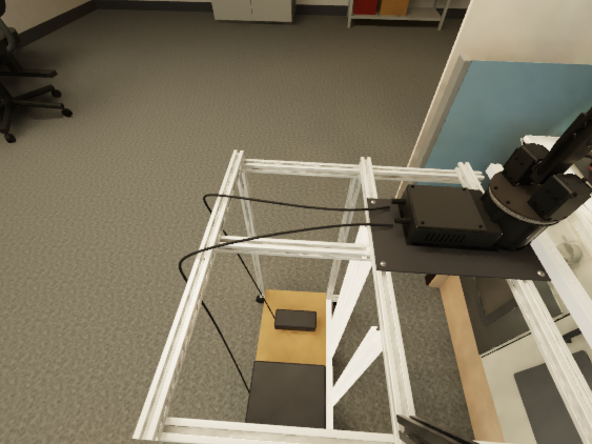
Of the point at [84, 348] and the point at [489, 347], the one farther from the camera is the point at [84, 348].
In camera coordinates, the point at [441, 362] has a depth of 37 inches.
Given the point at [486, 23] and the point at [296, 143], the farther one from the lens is the point at [296, 143].
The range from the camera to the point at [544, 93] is 27 inches.
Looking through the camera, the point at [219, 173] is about 62 inches away.
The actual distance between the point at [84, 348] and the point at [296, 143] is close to 56 inches.
